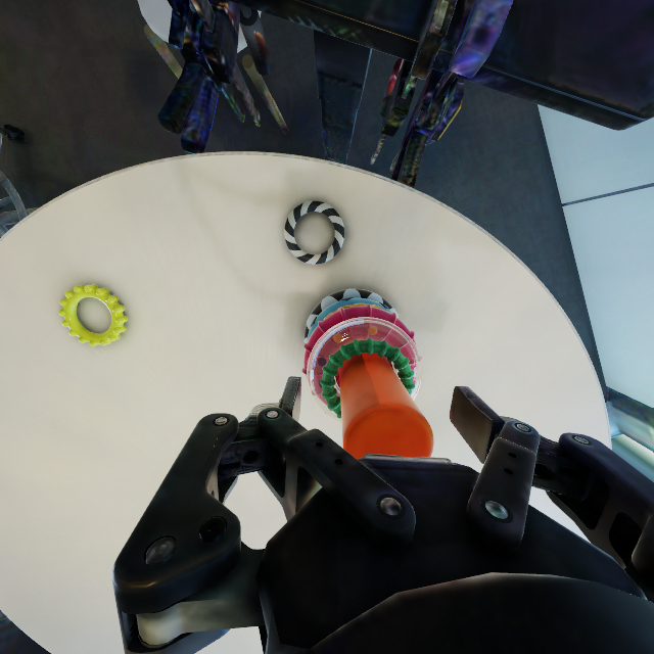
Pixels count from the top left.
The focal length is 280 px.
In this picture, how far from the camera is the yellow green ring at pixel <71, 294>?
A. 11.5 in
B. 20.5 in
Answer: A
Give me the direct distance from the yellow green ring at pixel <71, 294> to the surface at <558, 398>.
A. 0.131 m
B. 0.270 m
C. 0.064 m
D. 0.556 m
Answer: D
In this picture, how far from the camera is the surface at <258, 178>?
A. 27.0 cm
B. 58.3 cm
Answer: A
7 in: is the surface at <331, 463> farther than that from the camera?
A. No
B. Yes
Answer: A
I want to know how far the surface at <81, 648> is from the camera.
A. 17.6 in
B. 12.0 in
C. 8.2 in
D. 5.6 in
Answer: A
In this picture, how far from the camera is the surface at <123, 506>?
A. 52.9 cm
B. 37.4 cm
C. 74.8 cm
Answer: B
